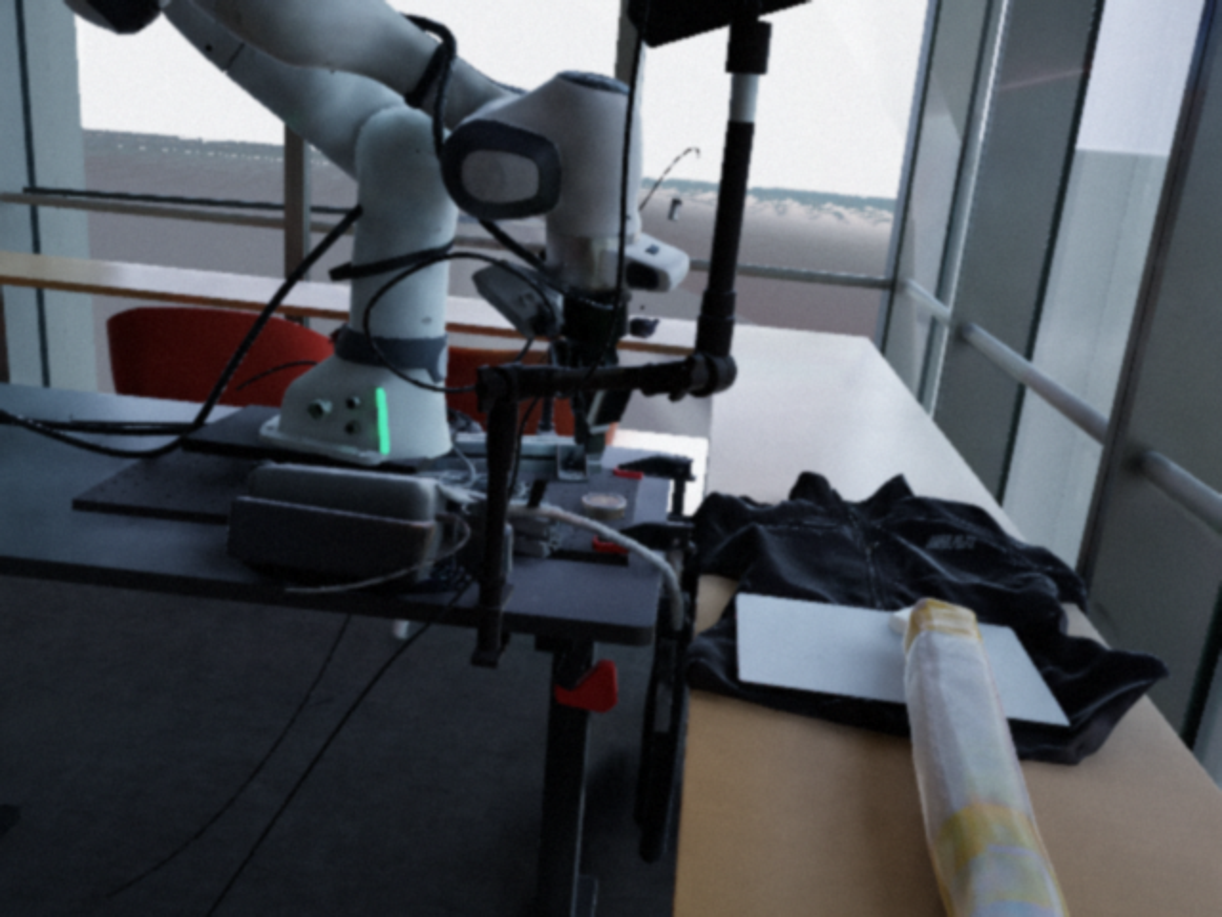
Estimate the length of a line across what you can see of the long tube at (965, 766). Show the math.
Real span ~ 7.6 cm
Edges: (918, 781), (1015, 751)
Apparent span = sqrt((1015 - 918)**2 + (781 - 751)**2) = 102 px
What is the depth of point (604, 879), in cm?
181.2
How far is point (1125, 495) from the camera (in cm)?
131.0
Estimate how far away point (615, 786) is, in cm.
208.1
